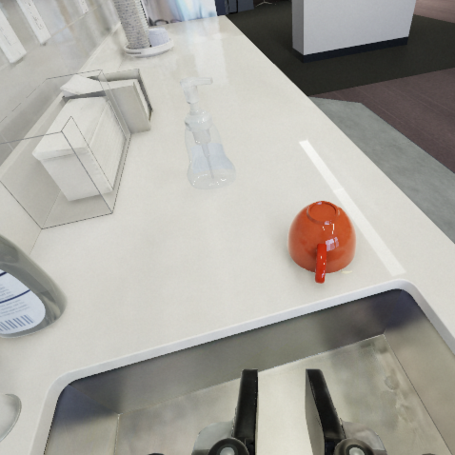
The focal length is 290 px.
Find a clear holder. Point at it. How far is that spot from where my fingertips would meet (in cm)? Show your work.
Where the fingertips would meet: pixel (280, 390), depth ≈ 12.4 cm
Clear holder: pixel (29, 165), depth ≈ 40.7 cm
Forward = object depth - fingertip depth = 40.7 - 12.4 = 28.3 cm
Right of the fingertips ≈ -33.9 cm
Down from the fingertips ≈ -13.9 cm
Total distance = sqrt(forward^2 + right^2 + down^2) = sqrt(28.3^2 + (-33.9)^2 + (-13.9)^2) = 46.3 cm
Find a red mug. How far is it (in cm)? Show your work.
Pixel: (327, 238)
Edges: (297, 213), (348, 265)
Span in pixels = sqrt((348 - 297)^2 + (265 - 213)^2) = 73 px
Physical span ≈ 9.1 cm
Distance from the camera = focal length * physical span / span in pixels = 290 * 9.1 / 73 = 36.2 cm
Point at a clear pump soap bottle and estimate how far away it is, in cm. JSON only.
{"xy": [207, 160], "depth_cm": 47.5}
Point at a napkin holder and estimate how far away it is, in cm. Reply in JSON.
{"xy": [134, 112], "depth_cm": 68.4}
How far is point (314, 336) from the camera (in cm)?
40.1
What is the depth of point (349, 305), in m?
0.365
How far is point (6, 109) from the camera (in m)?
0.482
